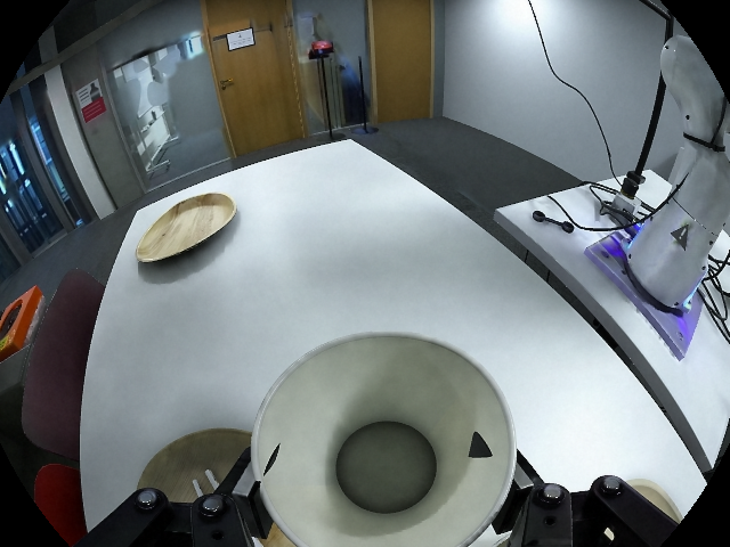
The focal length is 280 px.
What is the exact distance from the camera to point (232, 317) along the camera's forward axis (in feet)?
1.155

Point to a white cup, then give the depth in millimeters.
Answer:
(390, 419), 143 millimeters

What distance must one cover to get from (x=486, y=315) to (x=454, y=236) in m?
0.166

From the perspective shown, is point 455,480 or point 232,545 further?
point 455,480

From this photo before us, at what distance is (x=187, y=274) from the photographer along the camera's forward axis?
42.2 cm

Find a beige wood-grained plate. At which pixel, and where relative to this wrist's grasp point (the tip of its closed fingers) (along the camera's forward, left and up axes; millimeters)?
(211, 207), offset (479, 368, 223)

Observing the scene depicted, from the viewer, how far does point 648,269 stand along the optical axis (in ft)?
0.880

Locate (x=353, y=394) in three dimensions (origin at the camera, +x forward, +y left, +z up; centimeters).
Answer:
(11.6, 0.5, -5.4)

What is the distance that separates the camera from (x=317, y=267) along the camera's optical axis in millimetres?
414

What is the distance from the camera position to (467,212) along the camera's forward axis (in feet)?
5.961

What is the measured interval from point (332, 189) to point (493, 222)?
4.858 ft

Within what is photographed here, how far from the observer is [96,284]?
0.494 meters

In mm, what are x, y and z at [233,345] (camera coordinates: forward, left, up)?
(319, 168, -93)

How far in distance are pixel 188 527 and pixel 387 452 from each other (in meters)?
0.115

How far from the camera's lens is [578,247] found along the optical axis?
384 mm

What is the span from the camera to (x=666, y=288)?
0.241 meters

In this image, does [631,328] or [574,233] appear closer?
[631,328]

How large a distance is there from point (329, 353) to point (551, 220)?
1.658 feet

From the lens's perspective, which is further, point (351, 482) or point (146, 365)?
point (146, 365)
